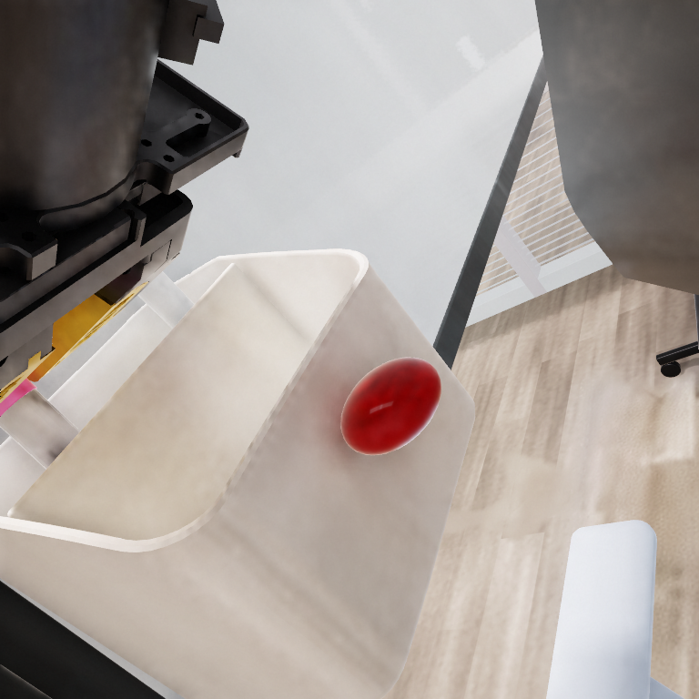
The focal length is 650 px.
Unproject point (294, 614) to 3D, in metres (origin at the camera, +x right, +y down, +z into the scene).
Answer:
(-0.013, 0.060, 0.147)

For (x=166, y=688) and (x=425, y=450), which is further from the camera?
(x=166, y=688)

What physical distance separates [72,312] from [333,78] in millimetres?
330

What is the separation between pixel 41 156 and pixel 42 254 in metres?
0.02

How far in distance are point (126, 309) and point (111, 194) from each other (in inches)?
5.55

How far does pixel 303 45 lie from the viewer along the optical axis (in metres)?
0.43

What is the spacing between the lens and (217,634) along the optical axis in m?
0.15

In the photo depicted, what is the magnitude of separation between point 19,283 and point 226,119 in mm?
74

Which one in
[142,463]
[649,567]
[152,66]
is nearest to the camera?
[152,66]

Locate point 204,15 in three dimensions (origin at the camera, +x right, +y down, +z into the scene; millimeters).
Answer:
(-27, -62, 120)

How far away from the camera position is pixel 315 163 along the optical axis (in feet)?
1.29

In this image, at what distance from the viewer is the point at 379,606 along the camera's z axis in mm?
163

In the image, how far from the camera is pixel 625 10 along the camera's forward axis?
0.07 metres

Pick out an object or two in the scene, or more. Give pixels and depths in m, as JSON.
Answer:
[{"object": "red ovoid", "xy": [396, 421], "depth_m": 0.156}]

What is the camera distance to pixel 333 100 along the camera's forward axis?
1.428ft

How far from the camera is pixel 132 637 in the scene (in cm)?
18.2

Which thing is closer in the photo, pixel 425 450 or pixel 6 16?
pixel 6 16

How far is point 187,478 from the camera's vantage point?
0.640 feet
